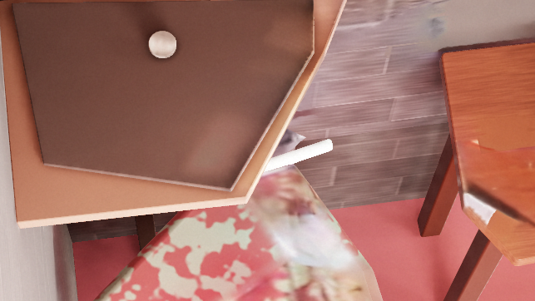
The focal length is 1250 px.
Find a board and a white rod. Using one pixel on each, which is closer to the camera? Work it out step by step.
Board: pixel (211, 128), depth ≈ 190.1 cm
White rod: pixel (303, 155), depth ≈ 244.7 cm
Comparison: 190.1 < 244.7
Closer: board
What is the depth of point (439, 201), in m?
2.819
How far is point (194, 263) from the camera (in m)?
2.377
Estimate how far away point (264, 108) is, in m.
1.910
